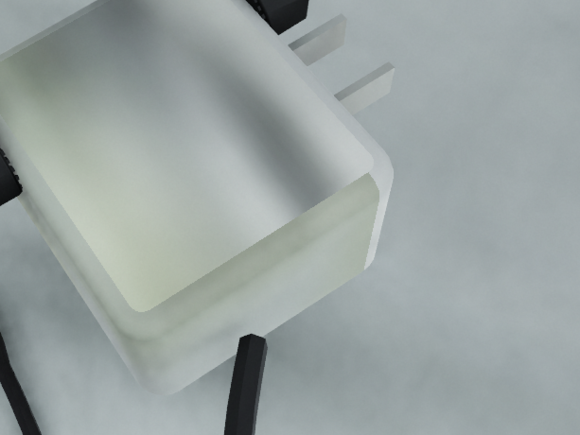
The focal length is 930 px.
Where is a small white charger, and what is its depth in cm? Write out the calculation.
Position in the image: (181, 200)
Opposite edges: (49, 247), (315, 75)
Apparent size = √((315 - 49)² + (247 - 75)²) = 317 px
Real size ≈ 4.6 cm
Distance from the camera = focal length × real size / apparent size = 930 × 4.6 / 317 = 13.5 cm
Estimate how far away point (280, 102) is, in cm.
13.5
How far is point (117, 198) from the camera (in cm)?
13.1
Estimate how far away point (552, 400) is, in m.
0.222
